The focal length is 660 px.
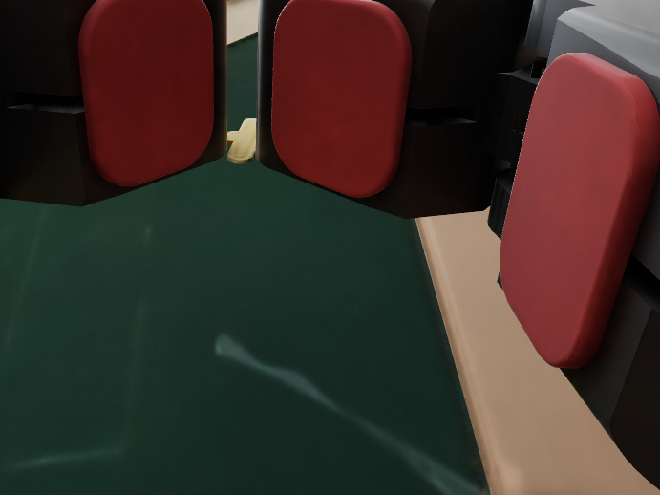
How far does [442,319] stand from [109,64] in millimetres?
144

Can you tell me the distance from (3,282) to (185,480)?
124 millimetres

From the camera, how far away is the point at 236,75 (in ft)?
1.110

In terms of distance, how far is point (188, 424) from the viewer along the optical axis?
202mm

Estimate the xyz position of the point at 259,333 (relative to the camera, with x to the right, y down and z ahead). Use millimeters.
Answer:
(-25, 30, 223)

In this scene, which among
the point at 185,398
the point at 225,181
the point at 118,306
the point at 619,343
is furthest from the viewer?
the point at 225,181

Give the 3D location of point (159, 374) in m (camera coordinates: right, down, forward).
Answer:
(-0.058, 0.043, 0.217)

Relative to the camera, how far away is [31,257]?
26.3 cm

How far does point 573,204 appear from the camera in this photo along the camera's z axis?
0.076 meters

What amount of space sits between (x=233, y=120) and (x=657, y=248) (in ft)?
0.871

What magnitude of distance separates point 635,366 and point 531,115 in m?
0.035

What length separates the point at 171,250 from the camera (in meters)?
0.256

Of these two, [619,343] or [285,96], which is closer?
[619,343]

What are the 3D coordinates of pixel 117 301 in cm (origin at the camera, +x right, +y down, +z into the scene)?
(-8.0, 2.0, 24.1)

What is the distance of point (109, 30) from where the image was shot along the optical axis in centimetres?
10.6

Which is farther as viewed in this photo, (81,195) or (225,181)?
(225,181)

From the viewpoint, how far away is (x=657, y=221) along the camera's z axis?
0.213 ft

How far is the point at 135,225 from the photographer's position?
26.9cm

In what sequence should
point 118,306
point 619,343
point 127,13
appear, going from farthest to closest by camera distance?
1. point 118,306
2. point 127,13
3. point 619,343

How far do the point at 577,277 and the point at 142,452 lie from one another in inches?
6.34

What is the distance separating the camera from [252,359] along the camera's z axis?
0.710 feet

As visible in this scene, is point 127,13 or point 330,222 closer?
point 127,13
